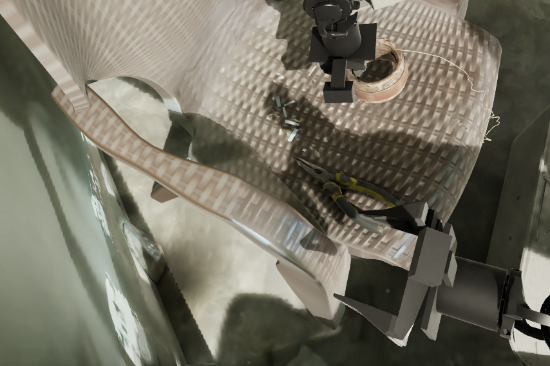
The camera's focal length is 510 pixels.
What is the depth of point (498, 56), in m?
0.888
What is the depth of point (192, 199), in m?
0.638
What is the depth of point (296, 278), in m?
0.735
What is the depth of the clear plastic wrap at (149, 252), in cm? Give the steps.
Real size ~ 12.9 cm
Endpoints: (130, 222), (162, 273)
Apparent size = sqrt((162 - 130)**2 + (273 - 222)**2) = 60 px
Depth = focal length * real size / apparent size = 510 * 12.9 / 60 = 109.7 cm
